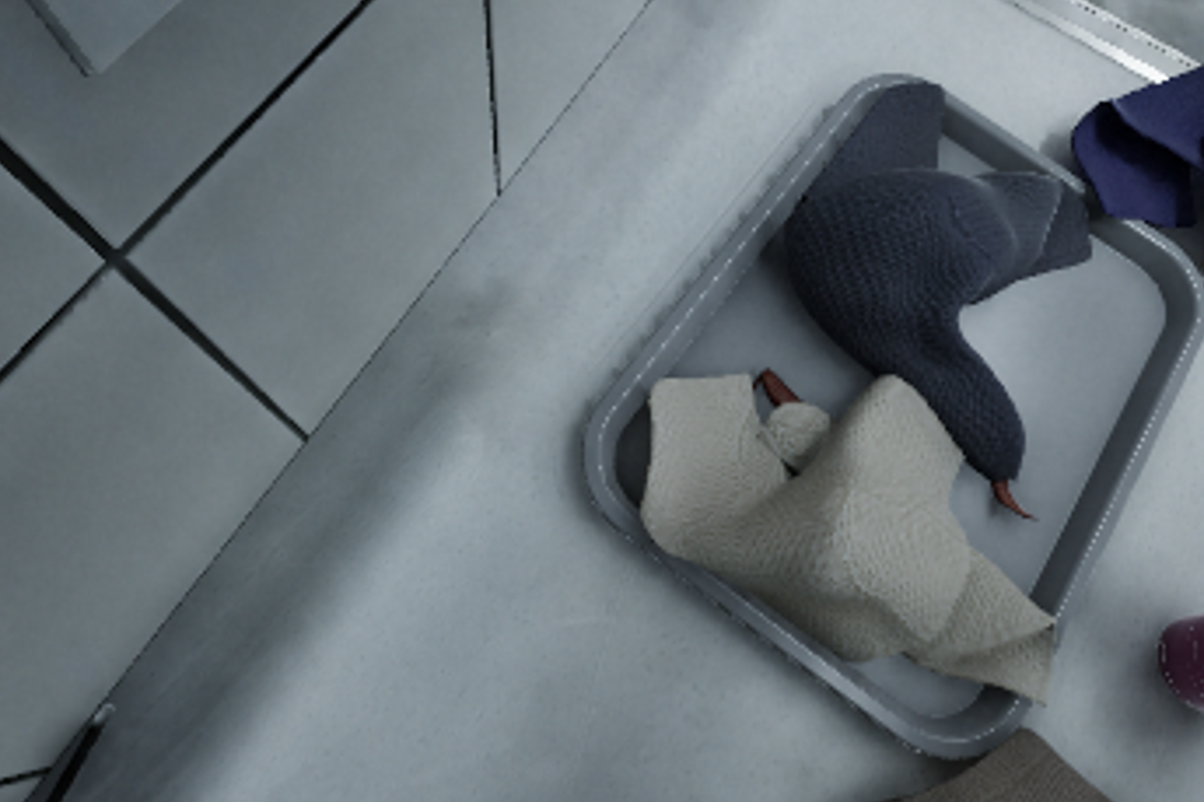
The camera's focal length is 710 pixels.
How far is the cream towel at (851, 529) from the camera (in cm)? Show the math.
Real size ≈ 17.0 cm
Edges: (825, 647), (887, 375)
Apparent size = √((887 − 825)² + (647 − 375)²) = 279 px
Distance = focal length × real size / apparent size = 710 × 17.0 / 279 = 43.3 cm
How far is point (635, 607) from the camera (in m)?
0.411
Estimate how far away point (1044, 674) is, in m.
0.407
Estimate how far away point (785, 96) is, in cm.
52.9
